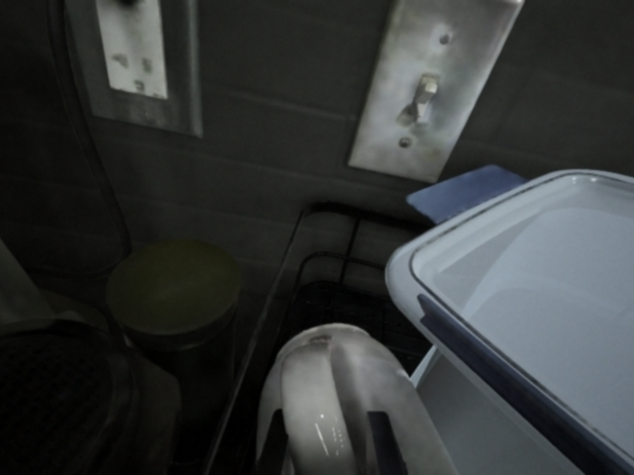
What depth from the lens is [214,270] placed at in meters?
0.168

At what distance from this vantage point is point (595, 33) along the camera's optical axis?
17.4 cm

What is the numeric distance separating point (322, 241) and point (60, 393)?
19.5 centimetres

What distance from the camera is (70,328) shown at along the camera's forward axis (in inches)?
5.14

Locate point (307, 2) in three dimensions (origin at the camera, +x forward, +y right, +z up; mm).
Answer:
(173, -5, 123)

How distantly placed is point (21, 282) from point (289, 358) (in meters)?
0.189

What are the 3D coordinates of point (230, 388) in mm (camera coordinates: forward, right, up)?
(223, -57, -101)

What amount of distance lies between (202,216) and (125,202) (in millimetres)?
59

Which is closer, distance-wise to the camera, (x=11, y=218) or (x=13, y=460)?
(x=13, y=460)

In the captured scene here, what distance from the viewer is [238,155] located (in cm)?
23.3

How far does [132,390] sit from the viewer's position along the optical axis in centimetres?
11.8

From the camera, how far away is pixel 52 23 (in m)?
0.135

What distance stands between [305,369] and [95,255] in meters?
0.278

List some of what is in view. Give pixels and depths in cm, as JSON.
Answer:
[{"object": "cable", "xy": [67, 83], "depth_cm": 14.4}]

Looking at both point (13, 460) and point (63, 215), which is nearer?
point (13, 460)

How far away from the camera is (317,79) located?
0.198m

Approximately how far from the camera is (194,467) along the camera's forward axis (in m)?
0.217

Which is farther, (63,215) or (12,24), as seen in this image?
(63,215)
